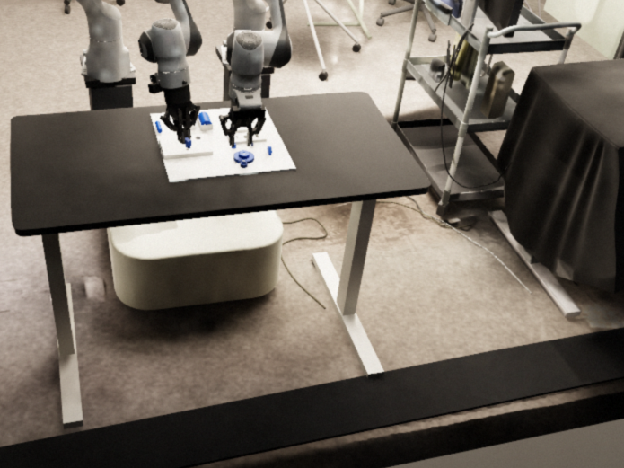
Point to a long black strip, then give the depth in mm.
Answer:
(138,445), 2430 mm

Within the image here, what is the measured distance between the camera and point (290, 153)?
2.39 metres

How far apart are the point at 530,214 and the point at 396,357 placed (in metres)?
0.84

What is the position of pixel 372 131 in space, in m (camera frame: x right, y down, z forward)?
(0.195, -0.334, 2.540)

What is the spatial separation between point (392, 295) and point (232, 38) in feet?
4.56

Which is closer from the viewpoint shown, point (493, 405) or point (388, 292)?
point (493, 405)

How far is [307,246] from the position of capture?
3.31 m

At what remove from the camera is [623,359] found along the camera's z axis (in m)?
2.96

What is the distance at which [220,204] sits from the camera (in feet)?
7.06

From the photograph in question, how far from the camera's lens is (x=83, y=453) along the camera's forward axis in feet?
7.82

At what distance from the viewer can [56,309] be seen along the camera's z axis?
2520 millimetres

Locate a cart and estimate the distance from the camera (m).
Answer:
(448, 163), 3.755 m

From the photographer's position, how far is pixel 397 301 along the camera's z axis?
3.10 metres

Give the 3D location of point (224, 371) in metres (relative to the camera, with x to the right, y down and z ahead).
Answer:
(-0.309, 0.487, 2.721)

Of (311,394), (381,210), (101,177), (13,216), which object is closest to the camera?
(13,216)

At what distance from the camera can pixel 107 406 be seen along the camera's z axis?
2547 millimetres

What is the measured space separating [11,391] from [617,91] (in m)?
2.44

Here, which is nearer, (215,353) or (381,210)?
(215,353)

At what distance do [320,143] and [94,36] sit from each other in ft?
2.72
